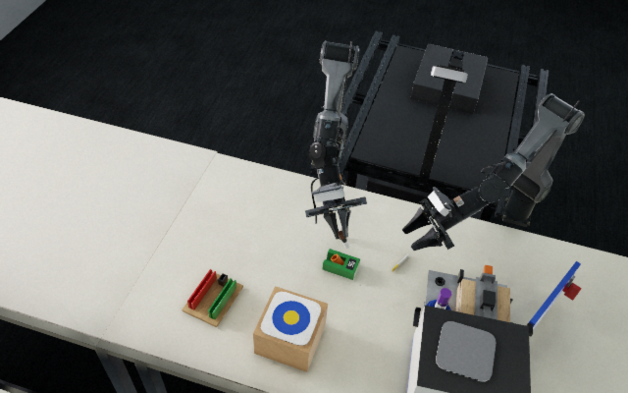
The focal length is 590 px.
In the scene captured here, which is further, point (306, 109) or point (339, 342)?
point (306, 109)

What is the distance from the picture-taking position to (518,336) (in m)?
1.345

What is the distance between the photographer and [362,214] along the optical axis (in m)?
1.779

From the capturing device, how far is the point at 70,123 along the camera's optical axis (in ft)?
6.496

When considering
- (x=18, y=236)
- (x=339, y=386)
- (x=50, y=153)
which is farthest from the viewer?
(x=50, y=153)

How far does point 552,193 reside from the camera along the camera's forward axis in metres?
2.889

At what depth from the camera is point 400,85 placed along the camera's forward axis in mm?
2194

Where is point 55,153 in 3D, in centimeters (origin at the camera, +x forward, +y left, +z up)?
(188.7, 82.1, 13.6)

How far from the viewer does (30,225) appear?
1700 millimetres

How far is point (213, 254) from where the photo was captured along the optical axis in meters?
1.661

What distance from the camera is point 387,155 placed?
1.955m

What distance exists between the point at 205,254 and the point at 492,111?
3.763 feet

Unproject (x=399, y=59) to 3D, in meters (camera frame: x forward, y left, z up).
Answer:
(2.300, -0.332, 0.530)

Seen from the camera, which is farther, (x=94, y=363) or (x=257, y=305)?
(x=94, y=363)

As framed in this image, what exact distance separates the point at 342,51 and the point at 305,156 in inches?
57.96

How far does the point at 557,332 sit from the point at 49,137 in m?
1.640

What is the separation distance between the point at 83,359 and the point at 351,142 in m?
1.291
